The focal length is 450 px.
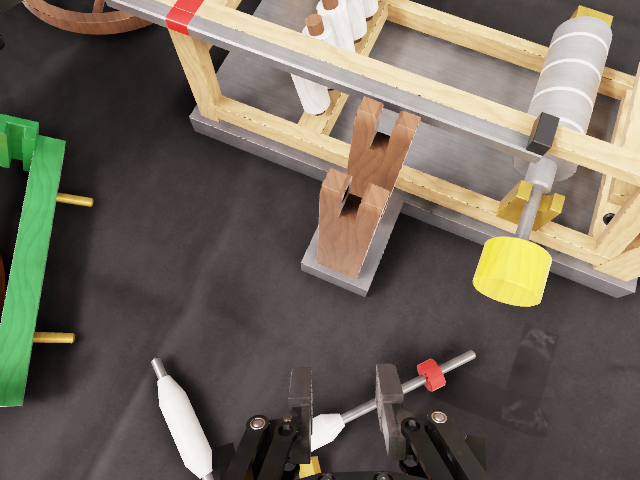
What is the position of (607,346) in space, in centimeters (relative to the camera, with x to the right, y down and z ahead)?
(15.1, 5.6, 23.7)

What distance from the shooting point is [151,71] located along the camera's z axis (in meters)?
0.29

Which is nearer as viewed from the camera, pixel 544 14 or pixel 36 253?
pixel 36 253

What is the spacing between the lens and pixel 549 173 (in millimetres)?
206

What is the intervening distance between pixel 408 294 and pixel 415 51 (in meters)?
0.15

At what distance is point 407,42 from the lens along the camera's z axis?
28.1cm

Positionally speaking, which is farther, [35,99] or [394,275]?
[35,99]

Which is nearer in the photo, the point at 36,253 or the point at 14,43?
the point at 36,253

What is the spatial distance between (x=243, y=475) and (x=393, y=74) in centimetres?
14.9

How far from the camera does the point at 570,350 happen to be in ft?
0.78

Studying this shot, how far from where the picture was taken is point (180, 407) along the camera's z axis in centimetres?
21.2

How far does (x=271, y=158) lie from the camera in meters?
0.26

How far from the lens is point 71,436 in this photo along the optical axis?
21.9 cm

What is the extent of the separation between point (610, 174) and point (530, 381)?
0.12 meters

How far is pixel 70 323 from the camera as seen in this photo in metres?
0.24

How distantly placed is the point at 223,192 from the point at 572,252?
19.1 centimetres

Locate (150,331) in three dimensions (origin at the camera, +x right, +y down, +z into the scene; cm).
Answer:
(-8.9, 4.8, 23.6)
